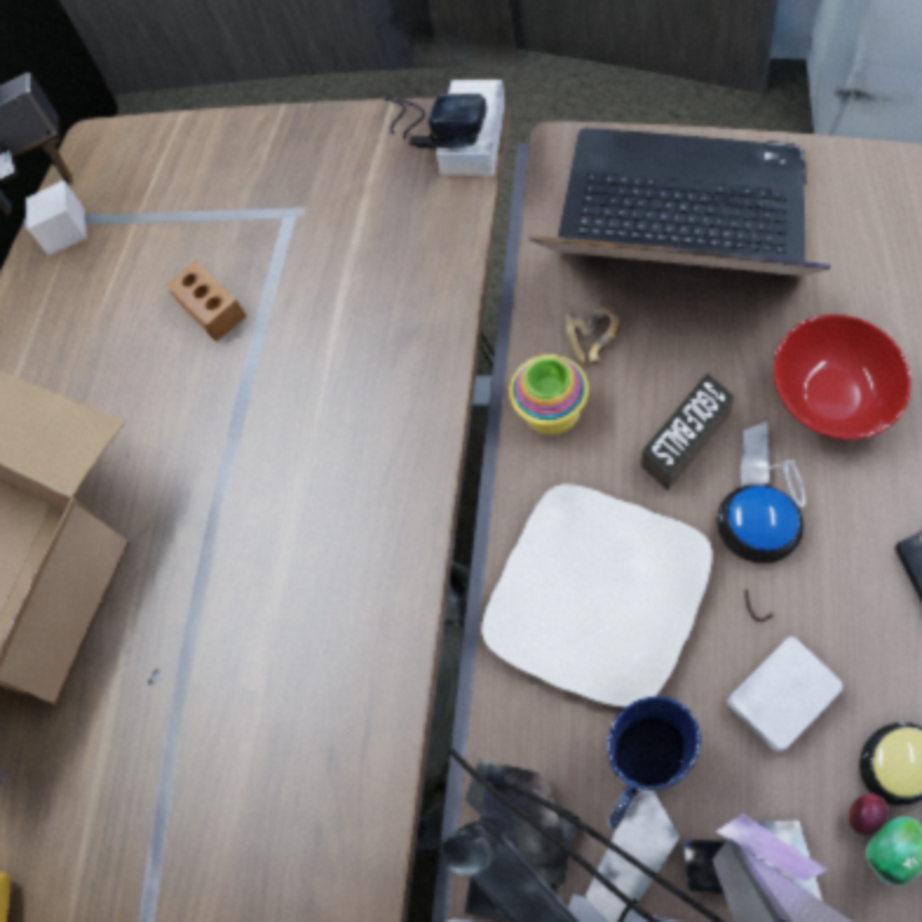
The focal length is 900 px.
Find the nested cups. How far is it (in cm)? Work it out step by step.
Location: (552, 376)
Endpoints: (523, 364), (576, 418)
Span in pixels = sqrt((576 - 523)**2 + (418 - 364)**2) = 76 px
Real span ~ 8.2 cm
Distance = focal length * real span / span in pixels = 900 * 8.2 / 76 = 97.1 cm
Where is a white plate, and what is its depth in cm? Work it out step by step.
Location: (613, 559)
Endpoints: (511, 554), (687, 636)
Span in pixels = sqrt((687 - 511)**2 + (636 - 554)**2) = 194 px
Real span ~ 20.2 cm
Distance = focal length * real span / span in pixels = 900 * 20.2 / 194 = 93.7 cm
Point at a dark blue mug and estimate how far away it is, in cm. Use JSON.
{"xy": [641, 761], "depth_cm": 81.3}
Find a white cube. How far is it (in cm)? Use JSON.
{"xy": [52, 226], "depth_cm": 116.0}
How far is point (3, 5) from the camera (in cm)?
205.7
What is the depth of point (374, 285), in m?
1.089
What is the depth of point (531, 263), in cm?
113.9
